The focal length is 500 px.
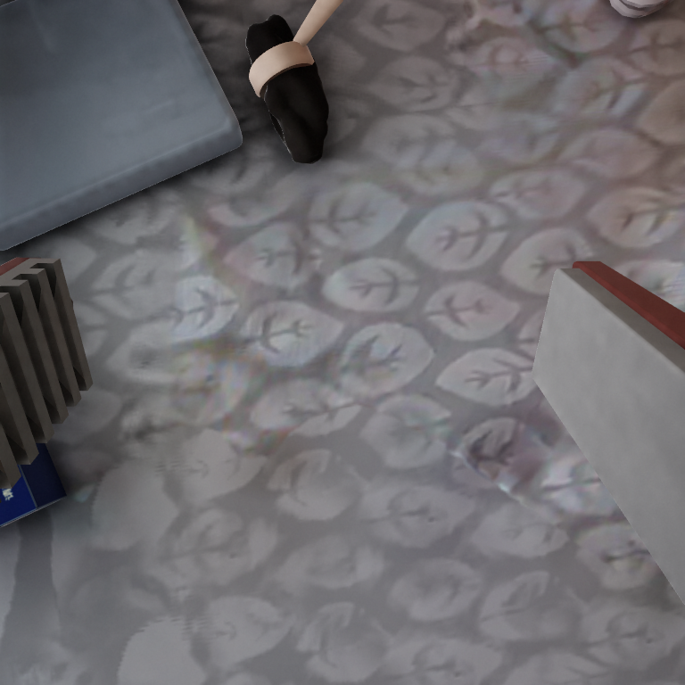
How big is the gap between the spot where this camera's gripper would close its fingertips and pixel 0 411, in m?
0.040

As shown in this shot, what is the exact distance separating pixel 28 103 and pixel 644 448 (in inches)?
6.37

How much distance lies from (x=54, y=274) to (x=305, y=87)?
99 millimetres

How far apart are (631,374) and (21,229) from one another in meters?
0.149

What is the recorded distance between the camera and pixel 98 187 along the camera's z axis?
13.5 cm

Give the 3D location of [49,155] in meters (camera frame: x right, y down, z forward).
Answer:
(-0.079, -0.050, 0.133)

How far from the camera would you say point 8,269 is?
6.3 centimetres

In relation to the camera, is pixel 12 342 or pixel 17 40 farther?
pixel 17 40

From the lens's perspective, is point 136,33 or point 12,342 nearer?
point 12,342

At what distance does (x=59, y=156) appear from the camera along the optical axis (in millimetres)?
133

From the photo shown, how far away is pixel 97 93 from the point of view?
136 mm

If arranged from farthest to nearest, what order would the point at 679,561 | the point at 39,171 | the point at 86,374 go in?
the point at 39,171, the point at 86,374, the point at 679,561

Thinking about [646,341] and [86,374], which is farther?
[86,374]

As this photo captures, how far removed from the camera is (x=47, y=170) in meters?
0.133

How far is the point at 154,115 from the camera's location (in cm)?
13.6

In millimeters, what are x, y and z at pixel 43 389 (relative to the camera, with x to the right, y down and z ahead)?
(-39, 6, 64)

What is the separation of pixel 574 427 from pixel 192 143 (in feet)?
0.400

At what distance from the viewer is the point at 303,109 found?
0.139 meters

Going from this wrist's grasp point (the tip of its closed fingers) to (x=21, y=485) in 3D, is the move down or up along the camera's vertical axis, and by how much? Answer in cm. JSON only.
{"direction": "down", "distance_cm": 3.9}

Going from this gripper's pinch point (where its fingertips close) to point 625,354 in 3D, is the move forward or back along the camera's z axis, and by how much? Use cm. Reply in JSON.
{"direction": "back", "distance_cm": 2.0}

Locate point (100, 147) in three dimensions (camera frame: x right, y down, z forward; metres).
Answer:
(-0.066, -0.053, 0.134)

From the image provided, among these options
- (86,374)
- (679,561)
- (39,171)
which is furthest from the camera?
(39,171)

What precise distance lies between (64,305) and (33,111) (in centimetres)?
9.9

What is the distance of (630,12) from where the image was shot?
16.0 cm

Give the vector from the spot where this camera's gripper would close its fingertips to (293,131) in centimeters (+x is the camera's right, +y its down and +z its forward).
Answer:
(-0.9, -5.7, 6.7)

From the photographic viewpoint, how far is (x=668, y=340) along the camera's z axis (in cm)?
5.0
